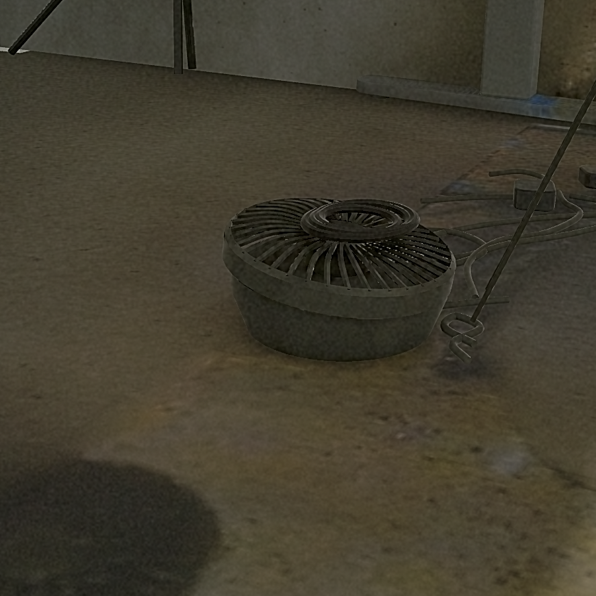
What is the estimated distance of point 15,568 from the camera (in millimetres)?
699

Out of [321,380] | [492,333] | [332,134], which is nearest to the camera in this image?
[321,380]

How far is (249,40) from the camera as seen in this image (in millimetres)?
2043

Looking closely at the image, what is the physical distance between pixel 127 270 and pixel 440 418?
1.388 ft

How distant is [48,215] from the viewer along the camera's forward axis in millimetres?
1338

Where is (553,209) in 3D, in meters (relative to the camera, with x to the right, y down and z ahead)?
(0.306, -0.106, 1.373)

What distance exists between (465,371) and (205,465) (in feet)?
0.845

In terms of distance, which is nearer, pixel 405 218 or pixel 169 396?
pixel 169 396

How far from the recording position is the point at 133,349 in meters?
0.994

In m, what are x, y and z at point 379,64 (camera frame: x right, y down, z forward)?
(0.137, -0.393, 1.941)

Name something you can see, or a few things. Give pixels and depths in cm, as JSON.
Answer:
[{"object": "floor fan", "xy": [295, 316], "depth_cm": 95.5}]

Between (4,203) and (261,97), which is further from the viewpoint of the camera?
(261,97)

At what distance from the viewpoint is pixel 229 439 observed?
33.43 inches

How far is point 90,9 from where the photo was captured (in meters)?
2.181

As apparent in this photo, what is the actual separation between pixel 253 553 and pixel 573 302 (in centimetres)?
51.0

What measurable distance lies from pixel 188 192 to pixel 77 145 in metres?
0.283

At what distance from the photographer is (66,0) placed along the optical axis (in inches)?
86.64

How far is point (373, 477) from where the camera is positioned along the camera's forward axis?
2.625 ft
